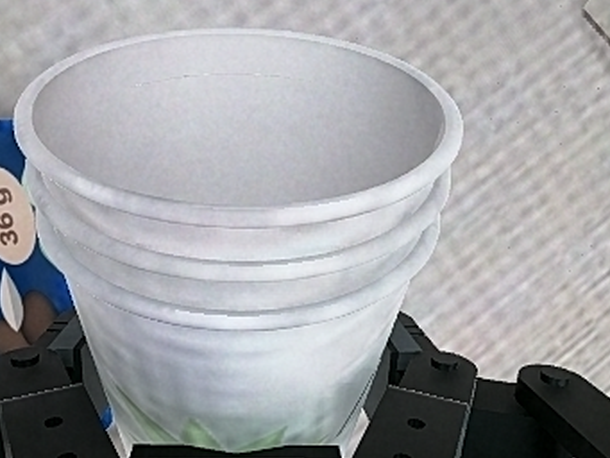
what depth is the spot at (158, 24) at
Tell me briefly.
Around 0.225 m.
What's the z-distance of the spot at (482, 432) from the camera? Tell me briefly.
I'd say 0.109 m.
How far does the paper cup at pixel (371, 147) lie from the point of view of this shot? Tell me briefly.
The paper cup at pixel (371, 147) sits about 0.120 m away.
From the camera, how far is the spot at (410, 147)? Tell me briefly.
The camera is 0.109 m from the spot at (410, 147).
If you measured straight from the spot at (410, 147) to the paper cup at pixel (371, 147) with a ruler, what would you get? Tell me briefly.
Just about 0.012 m.
Identify whichever of the spot at (102, 339) and the spot at (548, 40) lies farther from the camera. Tell me briefly.
The spot at (548, 40), it's more distant.
camera distance: the spot at (514, 401) less than the spot at (403, 238)?
No.
